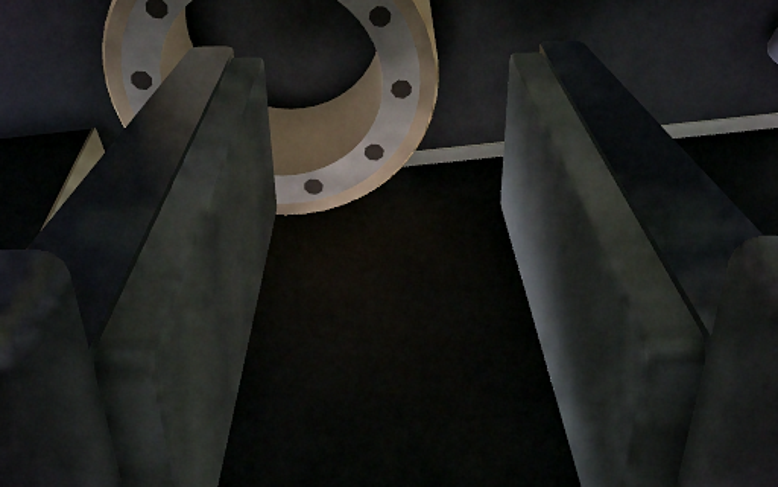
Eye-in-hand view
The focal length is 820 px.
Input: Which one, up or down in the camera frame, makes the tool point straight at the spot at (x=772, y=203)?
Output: down
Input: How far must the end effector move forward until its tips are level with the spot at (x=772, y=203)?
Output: 19 millimetres
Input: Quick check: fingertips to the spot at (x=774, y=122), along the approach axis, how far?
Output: 37 millimetres
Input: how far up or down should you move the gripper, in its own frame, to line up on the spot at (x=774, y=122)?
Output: down: 14 millimetres
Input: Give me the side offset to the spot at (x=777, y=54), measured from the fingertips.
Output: right: 53 millimetres
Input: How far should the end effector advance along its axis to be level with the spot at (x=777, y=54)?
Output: 27 millimetres
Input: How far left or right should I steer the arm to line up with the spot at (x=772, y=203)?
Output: right: 54 millimetres
